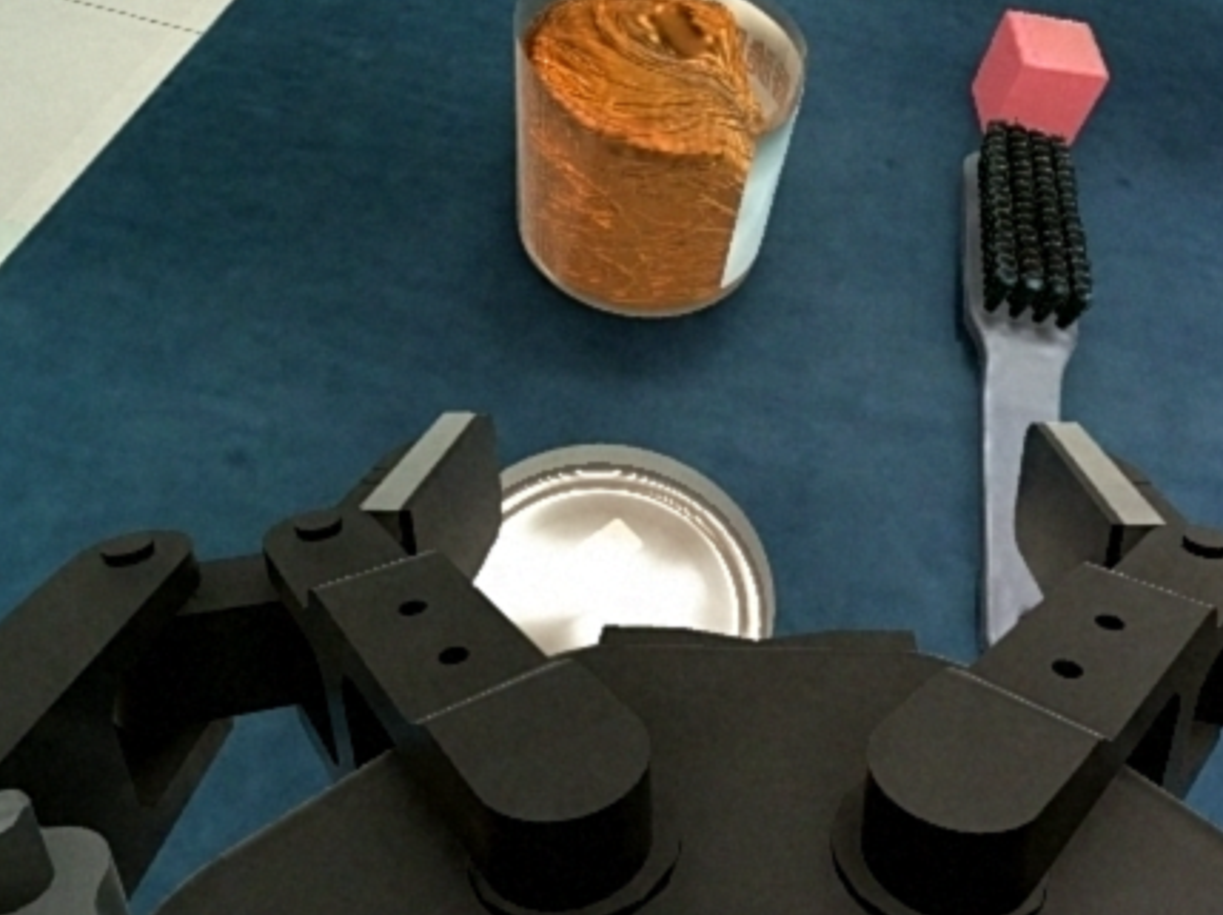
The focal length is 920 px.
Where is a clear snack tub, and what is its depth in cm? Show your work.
Location: (654, 141)
Endpoints: (516, 132), (791, 132)
Apparent size = 791 - 516 = 275 px
Real size ~ 7.5 cm
Distance from the camera = focal length * real size / apparent size = 920 * 7.5 / 275 = 25.1 cm
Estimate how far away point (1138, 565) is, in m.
0.099
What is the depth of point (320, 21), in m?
0.340
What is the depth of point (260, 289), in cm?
26.8
